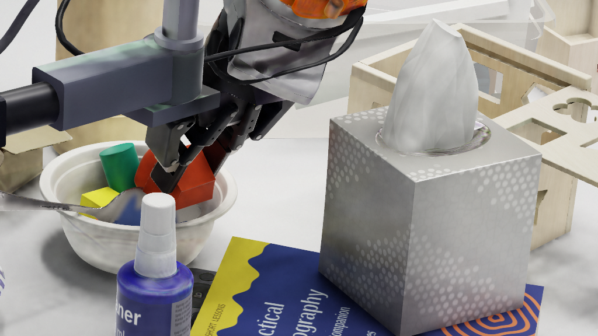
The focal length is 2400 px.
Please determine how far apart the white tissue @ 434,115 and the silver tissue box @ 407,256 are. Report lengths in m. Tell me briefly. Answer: About 0.10 meters, straight-line.
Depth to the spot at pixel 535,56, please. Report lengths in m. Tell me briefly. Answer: About 1.97 meters.
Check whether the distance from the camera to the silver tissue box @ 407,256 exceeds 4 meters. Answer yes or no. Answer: no
